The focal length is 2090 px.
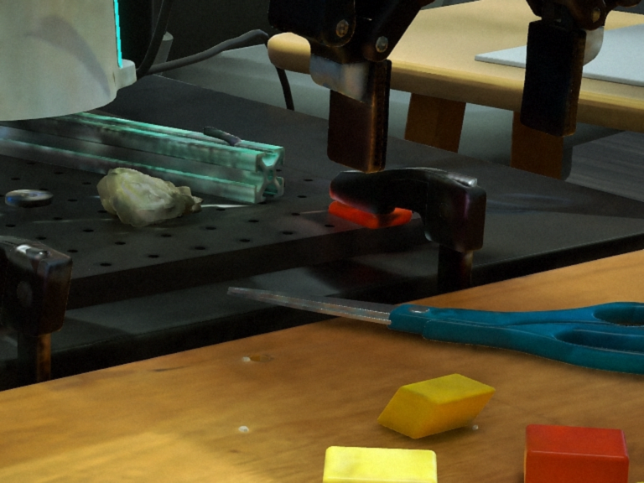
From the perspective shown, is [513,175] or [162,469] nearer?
[162,469]

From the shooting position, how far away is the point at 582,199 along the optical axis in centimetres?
111.3

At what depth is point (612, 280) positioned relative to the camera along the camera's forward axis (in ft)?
3.104

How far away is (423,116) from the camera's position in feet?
4.656

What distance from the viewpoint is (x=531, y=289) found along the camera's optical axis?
0.927 m

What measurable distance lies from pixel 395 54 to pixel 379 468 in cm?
75.2

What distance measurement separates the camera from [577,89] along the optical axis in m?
0.734

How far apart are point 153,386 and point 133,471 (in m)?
0.089

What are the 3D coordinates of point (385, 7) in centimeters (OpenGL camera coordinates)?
(2.0, 7.4, -66.1)

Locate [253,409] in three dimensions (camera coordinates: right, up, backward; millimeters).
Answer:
(-25, -61, -761)

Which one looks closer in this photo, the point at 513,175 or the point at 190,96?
the point at 513,175

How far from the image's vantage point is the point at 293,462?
71.0 centimetres

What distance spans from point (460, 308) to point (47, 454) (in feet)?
0.803

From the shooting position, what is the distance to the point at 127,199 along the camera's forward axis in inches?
37.56

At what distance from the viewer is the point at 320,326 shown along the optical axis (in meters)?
0.863

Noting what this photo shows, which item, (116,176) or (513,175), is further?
(513,175)

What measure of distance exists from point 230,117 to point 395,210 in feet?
1.048
